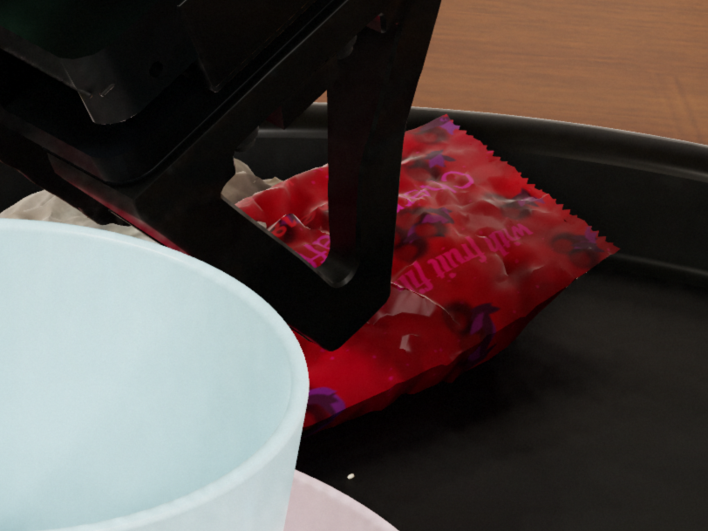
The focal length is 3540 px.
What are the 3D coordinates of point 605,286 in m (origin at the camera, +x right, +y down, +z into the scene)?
(0.045, 0.004, 0.640)

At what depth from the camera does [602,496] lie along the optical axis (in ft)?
1.89

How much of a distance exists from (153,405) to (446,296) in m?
0.16

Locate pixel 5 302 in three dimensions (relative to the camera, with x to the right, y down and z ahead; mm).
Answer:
(-44, 5, 450)

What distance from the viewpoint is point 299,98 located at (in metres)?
0.51

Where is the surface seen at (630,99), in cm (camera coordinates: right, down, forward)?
(5.7, -3.4, 72.3)

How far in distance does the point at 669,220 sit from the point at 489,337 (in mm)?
61

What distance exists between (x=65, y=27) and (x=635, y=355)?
17.0 centimetres

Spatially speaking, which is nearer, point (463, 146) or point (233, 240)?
point (233, 240)

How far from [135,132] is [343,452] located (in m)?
0.11

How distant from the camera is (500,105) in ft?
2.35

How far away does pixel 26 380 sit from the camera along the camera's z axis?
0.45 m

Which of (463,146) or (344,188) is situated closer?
(344,188)

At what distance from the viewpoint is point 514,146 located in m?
0.65

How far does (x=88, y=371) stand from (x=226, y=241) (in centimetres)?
7.3

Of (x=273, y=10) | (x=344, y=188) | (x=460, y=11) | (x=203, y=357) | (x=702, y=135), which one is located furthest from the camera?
(x=460, y=11)

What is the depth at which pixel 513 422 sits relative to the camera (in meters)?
0.59

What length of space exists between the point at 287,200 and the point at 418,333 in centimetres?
3.9

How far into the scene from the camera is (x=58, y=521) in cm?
46.0

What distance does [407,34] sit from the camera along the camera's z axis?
20.72 inches

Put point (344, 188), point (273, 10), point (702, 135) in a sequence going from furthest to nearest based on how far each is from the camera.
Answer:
point (702, 135) > point (344, 188) > point (273, 10)

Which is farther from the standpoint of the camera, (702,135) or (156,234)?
(702,135)

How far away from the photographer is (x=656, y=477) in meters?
0.58
